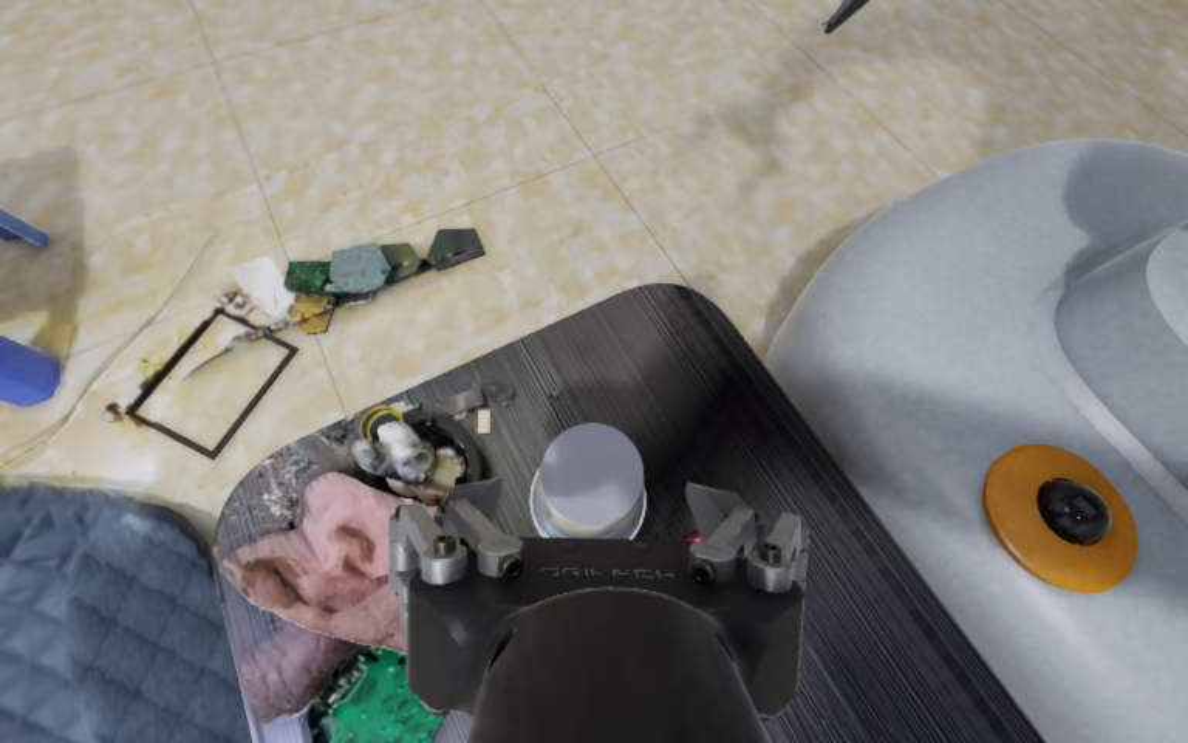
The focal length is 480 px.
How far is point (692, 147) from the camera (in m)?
0.829
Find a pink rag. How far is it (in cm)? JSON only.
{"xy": [334, 571], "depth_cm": 27.1}
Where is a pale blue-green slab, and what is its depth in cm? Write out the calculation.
Location: (359, 268)
Opposite edges: (329, 277), (388, 264)
Apparent size = √((388 - 329)² + (277 - 264)²) = 60 px
True size ≈ 8.1 cm
Depth = focal length · true size / apparent size = 480 · 8.1 / 60 = 64.8 cm
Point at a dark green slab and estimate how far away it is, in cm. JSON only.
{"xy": [296, 280], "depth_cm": 68.4}
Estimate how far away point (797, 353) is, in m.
0.461
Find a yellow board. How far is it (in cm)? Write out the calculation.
Location: (317, 308)
Opposite edges: (288, 312), (332, 317)
Apparent size = √((332 - 288)² + (317 - 312)²) = 44 px
True size ≈ 6.2 cm
Depth = focal length · true size / apparent size = 480 · 6.2 / 44 = 67.6 cm
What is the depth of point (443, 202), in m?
0.761
